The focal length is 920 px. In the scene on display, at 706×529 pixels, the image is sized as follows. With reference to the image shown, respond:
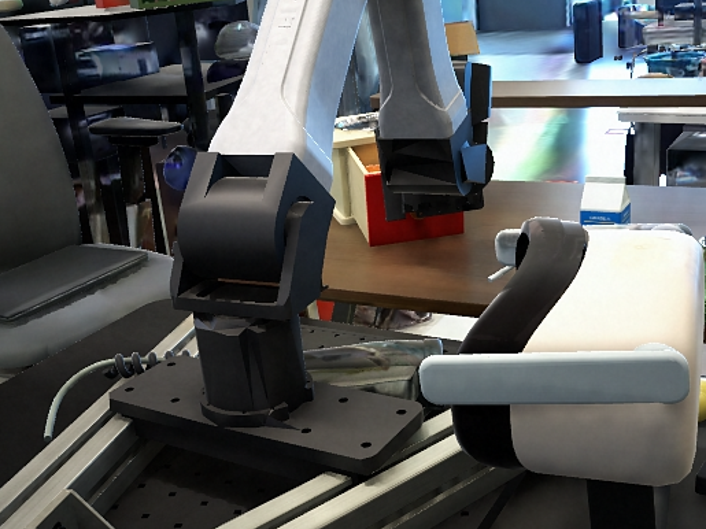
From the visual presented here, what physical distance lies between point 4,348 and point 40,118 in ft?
2.059

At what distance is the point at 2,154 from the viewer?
1927mm

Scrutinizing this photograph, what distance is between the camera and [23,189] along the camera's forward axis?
6.450 ft

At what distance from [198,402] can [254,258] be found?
0.111 metres

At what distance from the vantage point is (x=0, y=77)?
6.349ft

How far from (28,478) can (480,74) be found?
52.7 cm

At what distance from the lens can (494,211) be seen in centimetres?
116.8

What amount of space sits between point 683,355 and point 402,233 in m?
0.682

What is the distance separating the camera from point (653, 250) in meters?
0.478

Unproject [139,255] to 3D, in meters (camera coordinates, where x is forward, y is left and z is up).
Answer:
(1.873, 0.434, 0.018)

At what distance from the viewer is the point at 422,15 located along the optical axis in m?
0.713

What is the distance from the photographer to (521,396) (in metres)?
0.421

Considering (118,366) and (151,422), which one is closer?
(151,422)

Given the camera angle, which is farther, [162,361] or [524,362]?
[162,361]

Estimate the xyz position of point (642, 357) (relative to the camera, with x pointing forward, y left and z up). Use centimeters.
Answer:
(39.7, -12.4, -4.0)

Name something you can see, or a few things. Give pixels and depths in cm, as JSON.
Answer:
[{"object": "laptop", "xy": [52, 283], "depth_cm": 176.0}, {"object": "headset", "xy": [535, 396], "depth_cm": 41.9}]

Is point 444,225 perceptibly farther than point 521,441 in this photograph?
Yes

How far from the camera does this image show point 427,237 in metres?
1.085
